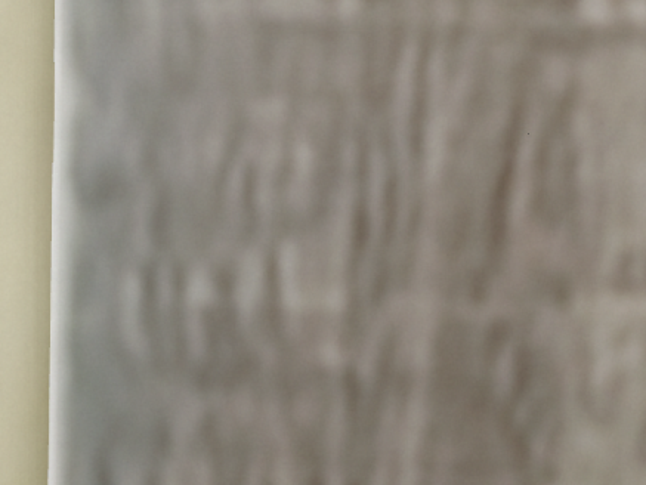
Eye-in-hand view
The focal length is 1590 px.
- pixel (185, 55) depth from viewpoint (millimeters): 114
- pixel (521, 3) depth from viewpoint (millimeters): 111
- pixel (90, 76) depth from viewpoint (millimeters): 115
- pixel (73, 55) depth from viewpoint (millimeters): 115
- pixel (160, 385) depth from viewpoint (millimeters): 115
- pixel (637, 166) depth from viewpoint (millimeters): 110
